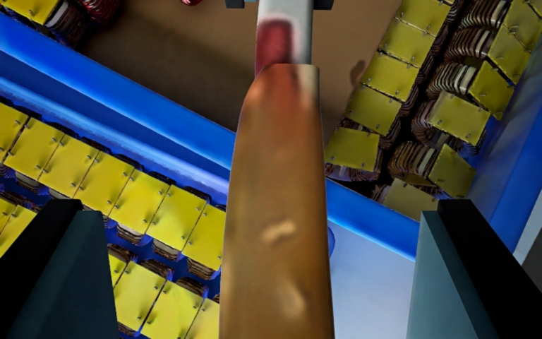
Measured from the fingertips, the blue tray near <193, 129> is 16.2cm away.
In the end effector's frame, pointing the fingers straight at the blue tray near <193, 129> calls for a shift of 2.9cm to the left and 3.7cm down.
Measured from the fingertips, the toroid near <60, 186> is 21.1cm away.
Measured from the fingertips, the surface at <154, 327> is 18.8cm away.
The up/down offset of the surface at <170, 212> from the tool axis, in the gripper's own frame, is 8.2cm down.
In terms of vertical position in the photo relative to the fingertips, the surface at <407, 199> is further up.
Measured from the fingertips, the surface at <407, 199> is 19.8cm away.
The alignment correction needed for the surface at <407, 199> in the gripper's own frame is 6.2cm to the right and 7.8cm down.
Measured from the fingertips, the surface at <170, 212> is 19.2cm away.
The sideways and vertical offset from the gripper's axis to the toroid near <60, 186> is 9.3cm to the left and 7.3cm down.
